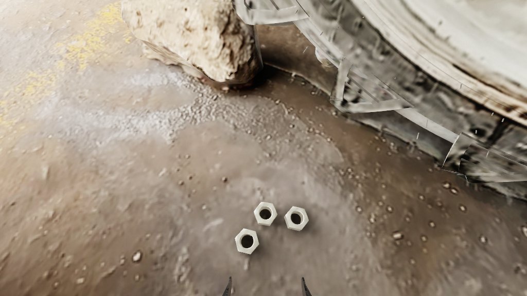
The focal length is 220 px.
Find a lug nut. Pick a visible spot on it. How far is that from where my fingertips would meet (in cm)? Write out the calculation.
Where the fingertips would meet: at (266, 280), depth ≈ 10.0 cm
Lug nut: at (260, 220), depth ≈ 20.6 cm
Forward = object depth - fingertip depth = 20.6 - 10.0 = 10.6 cm
Right of the fingertips ≈ -0.5 cm
Down from the fingertips ≈ 0.8 cm
Total distance = sqrt(forward^2 + right^2 + down^2) = sqrt(10.6^2 + (-0.5)^2 + 0.8^2) = 10.6 cm
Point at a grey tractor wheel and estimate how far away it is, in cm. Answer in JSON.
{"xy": [438, 99], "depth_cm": 18.9}
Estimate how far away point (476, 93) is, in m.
0.176
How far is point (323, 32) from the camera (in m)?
0.191
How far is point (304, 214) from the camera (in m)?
0.210
